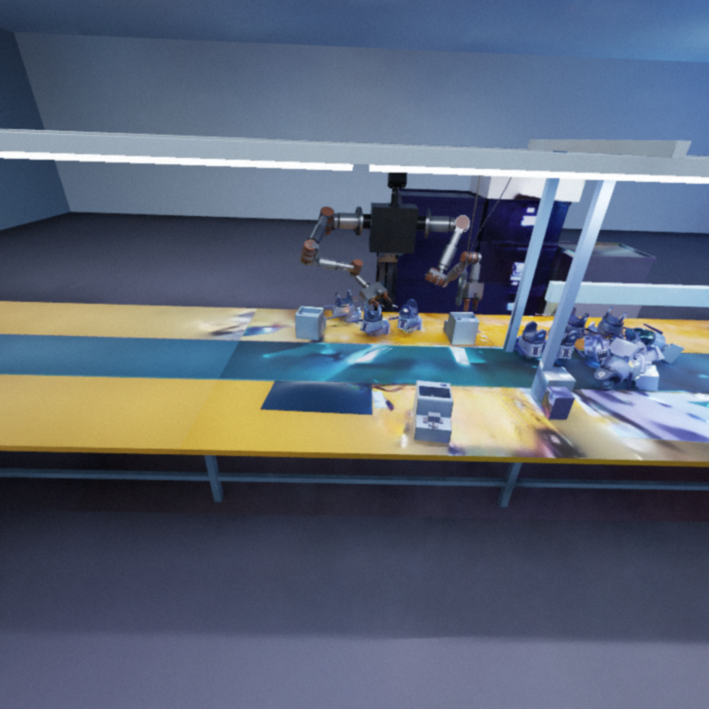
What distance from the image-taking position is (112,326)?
6.887ft

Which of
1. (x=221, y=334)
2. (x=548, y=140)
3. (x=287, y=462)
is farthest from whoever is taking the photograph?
(x=287, y=462)

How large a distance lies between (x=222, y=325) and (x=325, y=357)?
68.4 cm

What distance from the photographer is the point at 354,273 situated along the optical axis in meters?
2.273

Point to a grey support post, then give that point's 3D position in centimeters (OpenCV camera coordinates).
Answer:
(550, 183), at (82.5, -72.0, 159.7)

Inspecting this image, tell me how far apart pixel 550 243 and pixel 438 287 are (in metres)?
0.881

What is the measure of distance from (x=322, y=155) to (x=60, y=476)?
1984 millimetres

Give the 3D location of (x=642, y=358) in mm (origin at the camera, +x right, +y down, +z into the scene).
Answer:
(1328, 19, 1755)

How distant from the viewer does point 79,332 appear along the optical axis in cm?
202.0

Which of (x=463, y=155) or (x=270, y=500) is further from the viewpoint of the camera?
(x=270, y=500)

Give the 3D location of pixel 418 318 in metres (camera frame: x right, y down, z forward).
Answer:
(0.365, -0.208, 2.164)

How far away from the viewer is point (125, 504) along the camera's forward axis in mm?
1953

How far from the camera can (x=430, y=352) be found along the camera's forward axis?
6.464 feet

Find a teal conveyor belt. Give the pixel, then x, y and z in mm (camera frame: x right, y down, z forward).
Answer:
(481, 373), at (603, 90, 1805)

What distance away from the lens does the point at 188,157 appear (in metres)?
1.084

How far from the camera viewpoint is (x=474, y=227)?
9.240ft

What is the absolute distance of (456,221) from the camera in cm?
233.2

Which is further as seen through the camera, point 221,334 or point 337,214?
point 337,214

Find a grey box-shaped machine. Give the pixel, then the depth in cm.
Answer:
(465, 325), 199.2 cm

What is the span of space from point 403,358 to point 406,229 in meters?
0.938
